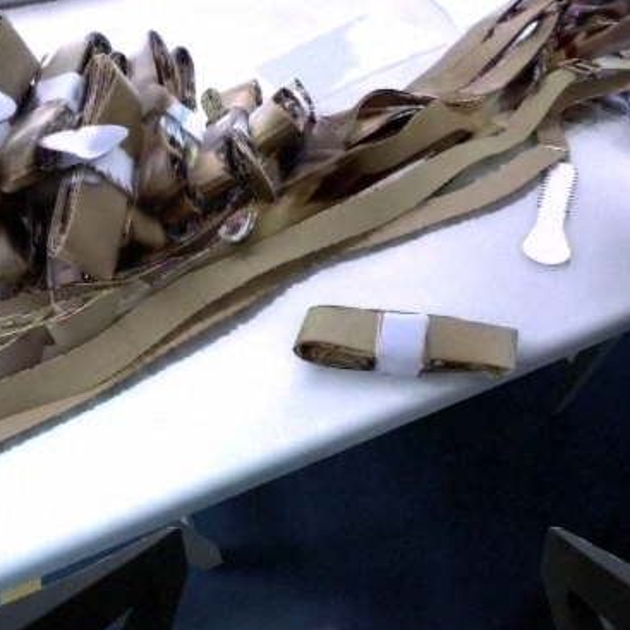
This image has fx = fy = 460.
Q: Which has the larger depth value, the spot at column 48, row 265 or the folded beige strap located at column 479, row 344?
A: spot at column 48, row 265
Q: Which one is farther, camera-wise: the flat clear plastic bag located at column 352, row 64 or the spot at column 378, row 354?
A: flat clear plastic bag located at column 352, row 64
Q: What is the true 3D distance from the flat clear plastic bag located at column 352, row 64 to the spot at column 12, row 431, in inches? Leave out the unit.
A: 26
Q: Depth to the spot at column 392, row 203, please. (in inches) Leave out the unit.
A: 21
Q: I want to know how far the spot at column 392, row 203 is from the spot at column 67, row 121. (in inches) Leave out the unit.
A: 12
